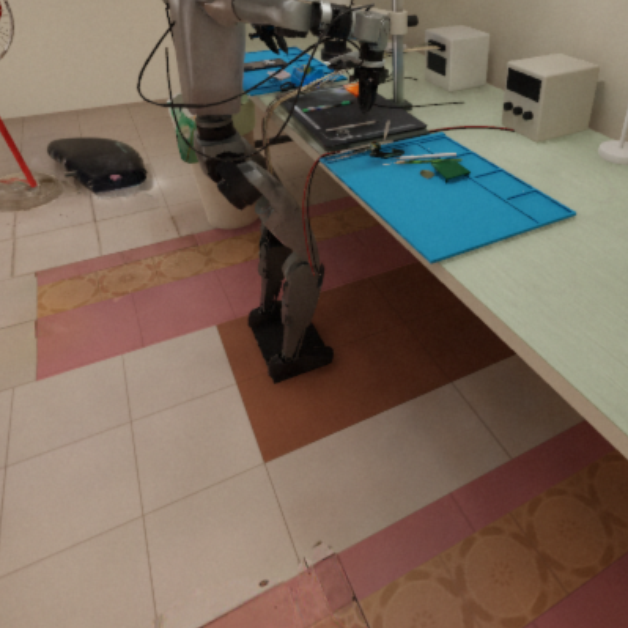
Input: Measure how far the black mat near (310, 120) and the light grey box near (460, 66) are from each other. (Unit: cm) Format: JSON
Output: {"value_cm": 47.1}
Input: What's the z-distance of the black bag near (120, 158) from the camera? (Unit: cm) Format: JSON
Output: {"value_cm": 274.7}
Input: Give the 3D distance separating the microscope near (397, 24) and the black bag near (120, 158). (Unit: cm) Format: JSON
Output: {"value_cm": 199.8}
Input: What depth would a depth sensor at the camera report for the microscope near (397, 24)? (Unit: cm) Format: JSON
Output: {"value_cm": 110.6}
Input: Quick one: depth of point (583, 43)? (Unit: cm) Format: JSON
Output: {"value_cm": 102.5}
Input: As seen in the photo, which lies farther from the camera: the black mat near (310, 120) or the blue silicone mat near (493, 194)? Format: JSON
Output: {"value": "black mat"}
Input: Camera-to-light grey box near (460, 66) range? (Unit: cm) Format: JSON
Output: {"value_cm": 128.7}
